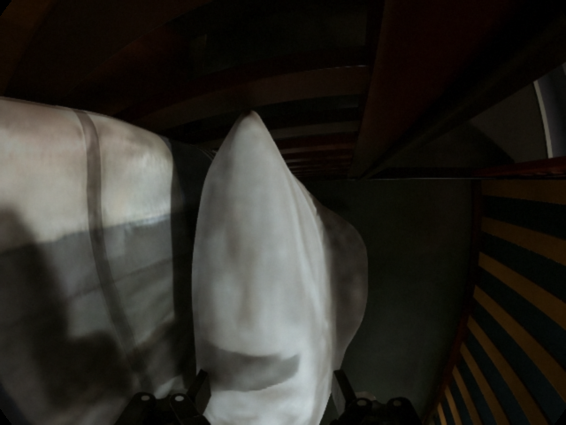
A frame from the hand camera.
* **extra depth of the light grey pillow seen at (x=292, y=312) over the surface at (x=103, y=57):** 80 millimetres
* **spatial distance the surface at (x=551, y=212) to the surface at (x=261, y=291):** 804 millimetres
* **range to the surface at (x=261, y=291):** 126 millimetres
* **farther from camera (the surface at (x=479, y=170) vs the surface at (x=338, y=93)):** the surface at (x=479, y=170)
